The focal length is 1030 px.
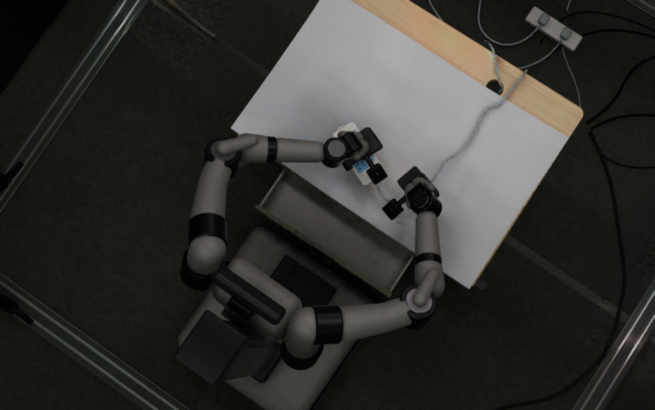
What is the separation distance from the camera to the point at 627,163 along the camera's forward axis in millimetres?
3492

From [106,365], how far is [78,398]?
0.484 feet

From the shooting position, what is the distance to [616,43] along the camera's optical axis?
3.550 meters

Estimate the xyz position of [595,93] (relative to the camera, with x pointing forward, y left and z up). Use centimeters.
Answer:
(352.9, -91.3, 38.1)

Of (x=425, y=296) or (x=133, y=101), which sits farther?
(x=133, y=101)

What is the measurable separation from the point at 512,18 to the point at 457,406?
1334 mm

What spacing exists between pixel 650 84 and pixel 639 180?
33.4cm

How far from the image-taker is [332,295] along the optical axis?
3.262 metres

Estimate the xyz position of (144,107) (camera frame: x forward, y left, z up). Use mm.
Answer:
(3576, 633, 335)

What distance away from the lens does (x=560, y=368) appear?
340.7cm

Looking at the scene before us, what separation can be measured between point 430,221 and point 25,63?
70.41 inches

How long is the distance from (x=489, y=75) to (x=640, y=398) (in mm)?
1240

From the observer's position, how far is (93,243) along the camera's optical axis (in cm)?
351.7

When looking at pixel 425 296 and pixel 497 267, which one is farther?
pixel 497 267

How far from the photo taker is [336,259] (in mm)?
2876

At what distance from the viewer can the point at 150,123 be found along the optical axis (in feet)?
11.703

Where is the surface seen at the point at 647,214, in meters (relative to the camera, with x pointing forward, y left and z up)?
(3.466, -1.072, -0.031)

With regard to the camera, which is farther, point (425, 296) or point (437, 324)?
point (437, 324)

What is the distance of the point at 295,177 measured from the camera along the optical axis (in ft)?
9.718

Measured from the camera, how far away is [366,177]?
2.802m

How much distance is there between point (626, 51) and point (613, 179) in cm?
44.6
